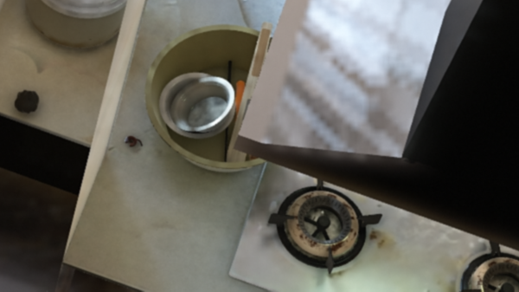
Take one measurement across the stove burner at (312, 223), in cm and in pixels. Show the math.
Physical size: about 15.0 cm
Edges: (287, 223), (357, 223)
Apparent size = 357 - 287 = 70 px
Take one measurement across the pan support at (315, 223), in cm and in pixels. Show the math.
Physical size: about 19.3 cm
Edges: (281, 204), (361, 249)
Apparent size = sqrt((361 - 281)^2 + (249 - 204)^2) = 92 px
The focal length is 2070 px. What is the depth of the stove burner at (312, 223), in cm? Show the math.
Depth = focal length * physical size / apparent size = 2070 * 15.0 / 70 = 443.6 cm
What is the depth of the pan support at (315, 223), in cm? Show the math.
Depth = focal length * physical size / apparent size = 2070 * 19.3 / 92 = 434.2 cm
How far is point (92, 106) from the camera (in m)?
4.417
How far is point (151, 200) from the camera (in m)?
4.327
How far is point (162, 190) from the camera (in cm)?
434.4
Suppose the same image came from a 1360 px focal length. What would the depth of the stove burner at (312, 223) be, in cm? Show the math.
Depth = focal length * physical size / apparent size = 1360 * 15.0 / 70 = 291.4 cm
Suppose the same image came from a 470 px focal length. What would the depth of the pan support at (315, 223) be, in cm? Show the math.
Depth = focal length * physical size / apparent size = 470 * 19.3 / 92 = 98.6 cm
